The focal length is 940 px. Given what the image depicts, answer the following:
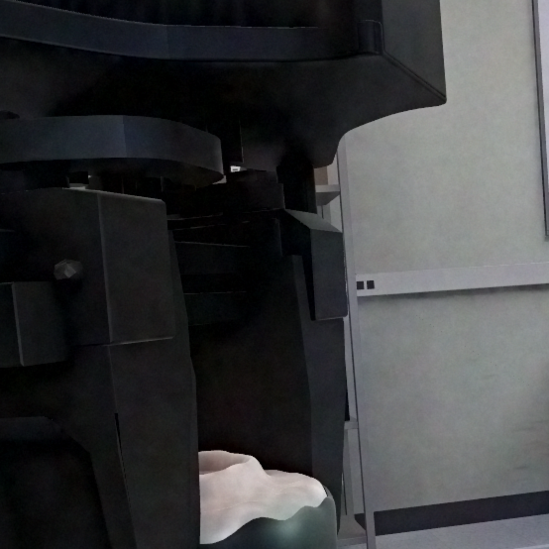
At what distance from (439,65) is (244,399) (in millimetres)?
51

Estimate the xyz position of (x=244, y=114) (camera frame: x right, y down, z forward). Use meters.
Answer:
(-0.003, -0.019, 0.116)

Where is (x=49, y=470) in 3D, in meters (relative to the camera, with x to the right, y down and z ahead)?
(-0.023, 0.020, 0.097)

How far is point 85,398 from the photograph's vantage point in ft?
0.282

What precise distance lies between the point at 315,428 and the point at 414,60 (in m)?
0.051

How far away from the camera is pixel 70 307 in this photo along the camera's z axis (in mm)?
86

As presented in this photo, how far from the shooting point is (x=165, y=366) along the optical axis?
0.093 meters

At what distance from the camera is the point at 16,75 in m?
0.093

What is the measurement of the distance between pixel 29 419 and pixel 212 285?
4.2 cm

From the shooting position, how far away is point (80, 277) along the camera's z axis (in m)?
0.085

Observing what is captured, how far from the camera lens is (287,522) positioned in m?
0.103

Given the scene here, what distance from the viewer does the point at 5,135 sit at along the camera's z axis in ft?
0.291

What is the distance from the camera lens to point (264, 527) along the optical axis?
100 millimetres

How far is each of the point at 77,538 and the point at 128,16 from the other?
5.4 cm

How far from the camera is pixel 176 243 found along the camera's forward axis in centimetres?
11.3

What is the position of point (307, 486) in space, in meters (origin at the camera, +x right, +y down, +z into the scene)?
(0.004, 0.026, 0.115)

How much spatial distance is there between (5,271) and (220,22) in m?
0.033
